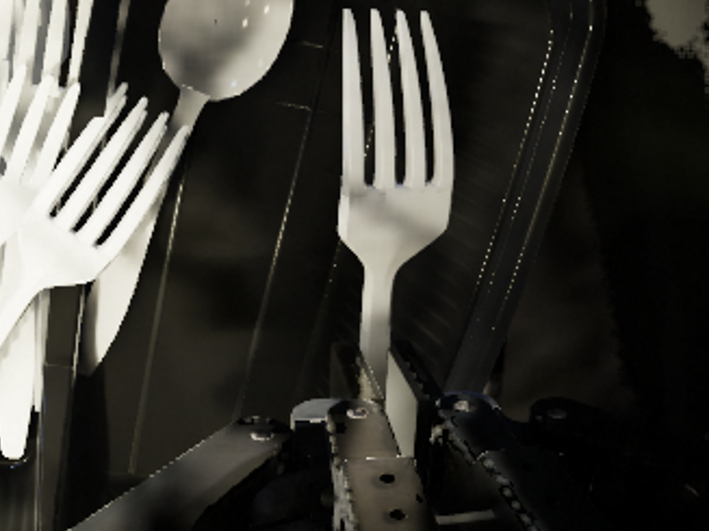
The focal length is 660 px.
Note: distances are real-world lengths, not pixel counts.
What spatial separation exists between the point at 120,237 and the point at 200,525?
0.298 ft

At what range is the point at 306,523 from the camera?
11.7 centimetres

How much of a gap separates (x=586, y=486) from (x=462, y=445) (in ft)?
0.114

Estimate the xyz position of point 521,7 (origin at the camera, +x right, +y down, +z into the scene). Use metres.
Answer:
(0.045, -0.066, 0.160)

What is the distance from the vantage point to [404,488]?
92 millimetres

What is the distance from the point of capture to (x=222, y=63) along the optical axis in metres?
0.188

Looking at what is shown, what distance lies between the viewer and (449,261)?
7.39 inches

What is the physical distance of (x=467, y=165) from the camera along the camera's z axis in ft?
0.596

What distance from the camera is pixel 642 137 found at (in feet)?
0.503

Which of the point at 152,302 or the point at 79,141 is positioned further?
the point at 152,302

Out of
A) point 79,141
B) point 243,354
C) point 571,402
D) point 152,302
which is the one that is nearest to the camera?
point 571,402

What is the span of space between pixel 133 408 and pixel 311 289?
7.9 centimetres

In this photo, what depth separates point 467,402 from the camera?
0.414ft

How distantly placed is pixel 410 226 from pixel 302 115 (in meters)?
0.082

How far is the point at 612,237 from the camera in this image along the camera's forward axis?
174mm

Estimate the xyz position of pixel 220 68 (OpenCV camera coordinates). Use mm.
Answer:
(-39, -59, 188)
